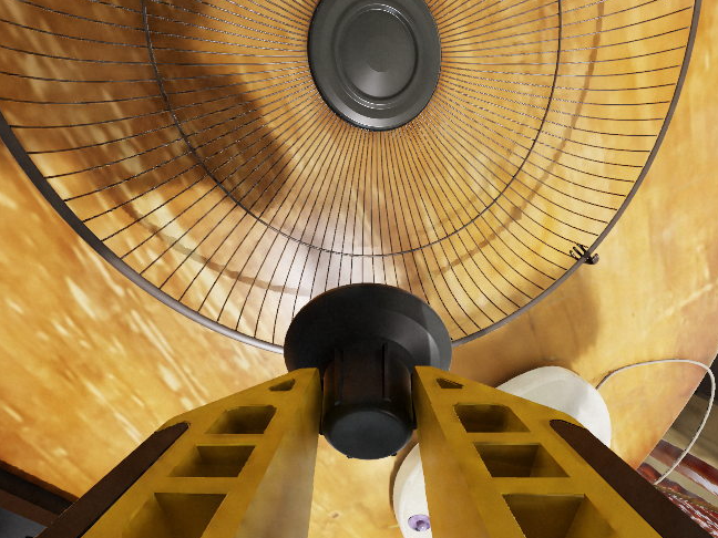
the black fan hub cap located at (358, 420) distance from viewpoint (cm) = 9
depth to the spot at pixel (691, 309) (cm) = 44
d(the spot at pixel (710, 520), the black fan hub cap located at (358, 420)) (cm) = 97
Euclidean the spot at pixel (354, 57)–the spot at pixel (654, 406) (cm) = 59
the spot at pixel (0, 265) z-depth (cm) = 22
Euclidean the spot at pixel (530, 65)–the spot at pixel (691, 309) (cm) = 39
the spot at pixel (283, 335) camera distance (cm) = 29
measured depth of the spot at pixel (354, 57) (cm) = 24
